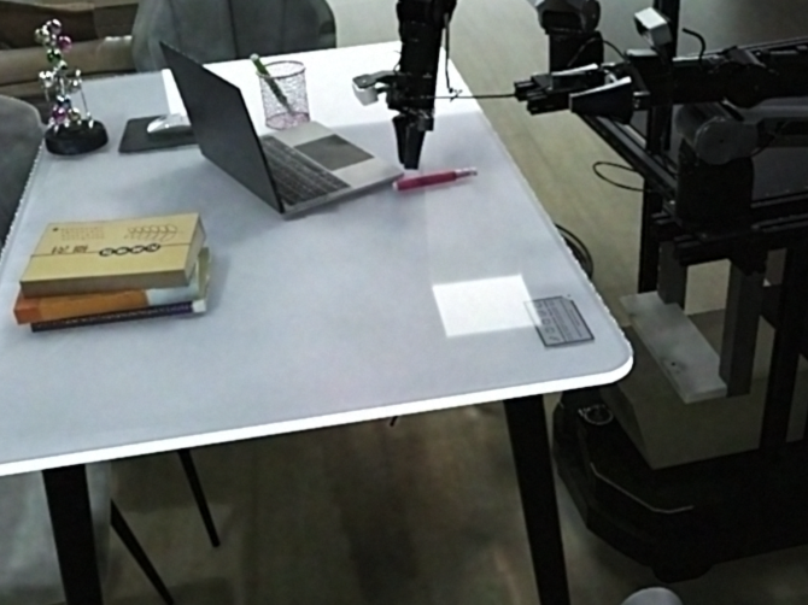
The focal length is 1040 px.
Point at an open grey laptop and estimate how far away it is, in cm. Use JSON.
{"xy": [216, 106], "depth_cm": 149.6}
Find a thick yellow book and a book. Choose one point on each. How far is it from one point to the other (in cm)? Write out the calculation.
Thick yellow book: at (118, 256), depth: about 130.5 cm
Book: at (58, 305), depth: about 127.0 cm
Offset across the image: about 9.0 cm
Depth offset = 130.5 - 127.0 = 3.5 cm
Straight-line distance = sqrt(offset across the image^2 + depth offset^2) = sqrt(9.0^2 + 3.5^2) = 9.7 cm
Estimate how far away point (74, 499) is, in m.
1.213
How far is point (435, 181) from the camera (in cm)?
154.7
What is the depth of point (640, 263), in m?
2.098
